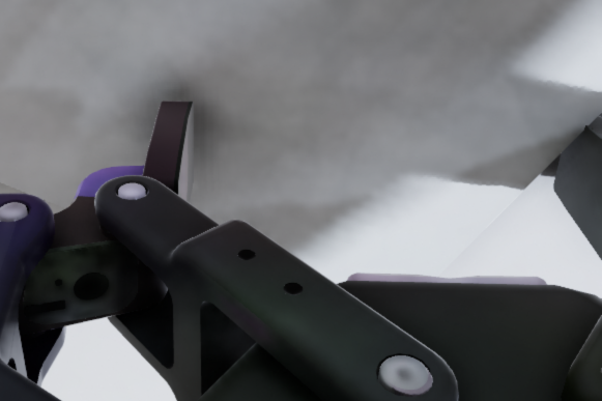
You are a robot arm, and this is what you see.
Q: whats the distance to the surface at (82, 354) from the gripper fingers
Round it.
A: around 16 cm
Q: Is the surface at (63, 387) positioned to the left or right of the gripper in this frame?
A: left
Q: How far in front of the end effector tip, along its axis, is the surface at (63, 387)? Round it.
A: around 5 cm
